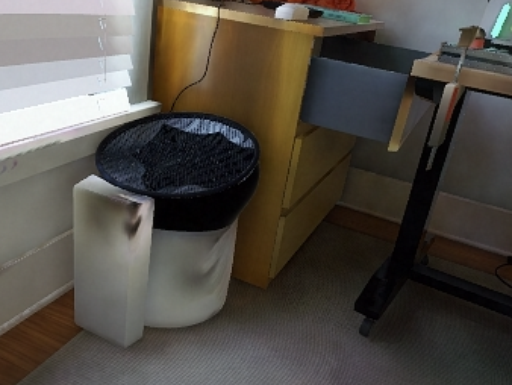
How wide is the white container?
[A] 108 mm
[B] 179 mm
[B] 179 mm
